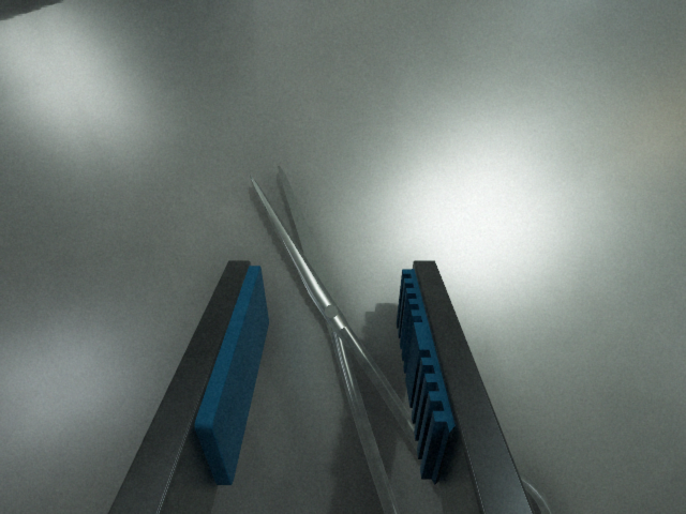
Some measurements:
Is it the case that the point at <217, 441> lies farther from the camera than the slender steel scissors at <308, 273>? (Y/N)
N.

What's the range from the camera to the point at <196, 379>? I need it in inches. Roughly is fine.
Roughly 3 in.

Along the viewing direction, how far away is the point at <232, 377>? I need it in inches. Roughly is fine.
Roughly 3 in.

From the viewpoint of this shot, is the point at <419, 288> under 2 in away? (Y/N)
N.

